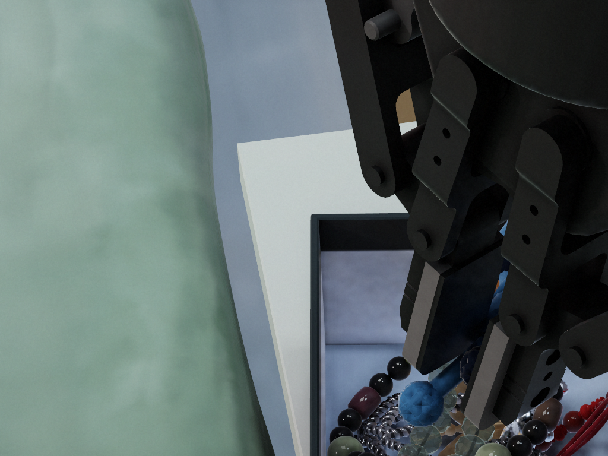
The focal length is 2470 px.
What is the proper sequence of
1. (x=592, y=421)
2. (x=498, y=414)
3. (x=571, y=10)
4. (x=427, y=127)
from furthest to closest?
(x=592, y=421)
(x=498, y=414)
(x=427, y=127)
(x=571, y=10)

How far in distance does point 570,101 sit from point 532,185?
4.3cm

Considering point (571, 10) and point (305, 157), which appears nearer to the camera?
point (571, 10)

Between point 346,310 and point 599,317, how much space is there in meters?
0.187

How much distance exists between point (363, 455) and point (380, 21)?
0.497ft

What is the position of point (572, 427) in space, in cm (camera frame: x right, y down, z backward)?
(7.6, 5.6, -69.7)

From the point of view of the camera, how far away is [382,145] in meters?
0.577

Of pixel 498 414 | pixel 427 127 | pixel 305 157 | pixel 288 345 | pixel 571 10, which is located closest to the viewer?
pixel 571 10

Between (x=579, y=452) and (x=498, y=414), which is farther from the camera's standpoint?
(x=579, y=452)

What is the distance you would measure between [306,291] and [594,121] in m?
0.245

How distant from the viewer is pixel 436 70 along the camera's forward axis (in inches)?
21.74

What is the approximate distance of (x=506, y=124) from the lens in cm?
54.1

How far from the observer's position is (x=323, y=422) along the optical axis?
68.6 cm

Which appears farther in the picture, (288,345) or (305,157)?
(305,157)

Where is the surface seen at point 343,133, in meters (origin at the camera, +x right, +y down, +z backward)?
(0.013, -0.030, -0.798)

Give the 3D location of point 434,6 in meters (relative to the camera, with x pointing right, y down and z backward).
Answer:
(0.027, -0.045, -0.504)

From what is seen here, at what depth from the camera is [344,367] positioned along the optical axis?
28.63 inches

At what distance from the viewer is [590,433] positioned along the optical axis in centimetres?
67.4

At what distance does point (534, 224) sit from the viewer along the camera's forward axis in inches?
21.18

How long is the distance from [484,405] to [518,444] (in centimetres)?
7.6

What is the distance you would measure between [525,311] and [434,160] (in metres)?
0.041

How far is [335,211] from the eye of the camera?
77.5cm

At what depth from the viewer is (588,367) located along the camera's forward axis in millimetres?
553
